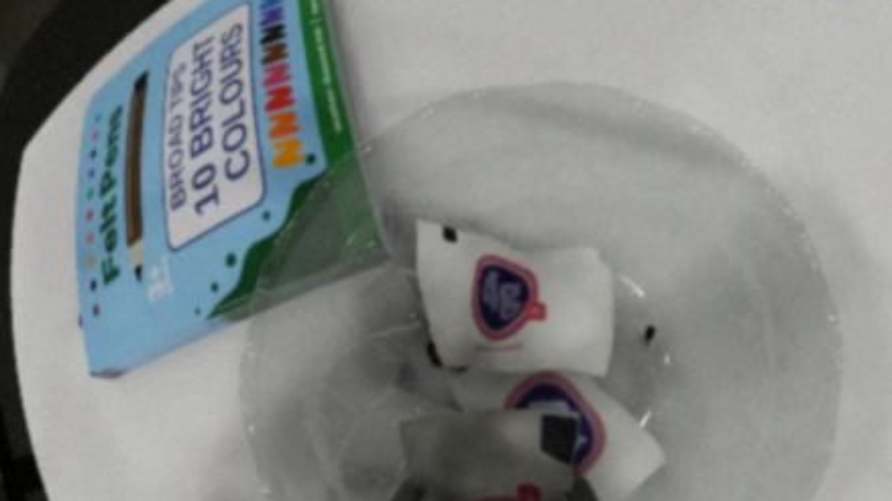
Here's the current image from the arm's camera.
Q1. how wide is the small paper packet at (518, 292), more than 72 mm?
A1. Nope

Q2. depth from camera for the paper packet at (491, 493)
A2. 6.3 cm

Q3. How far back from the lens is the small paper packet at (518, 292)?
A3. 10.4 cm

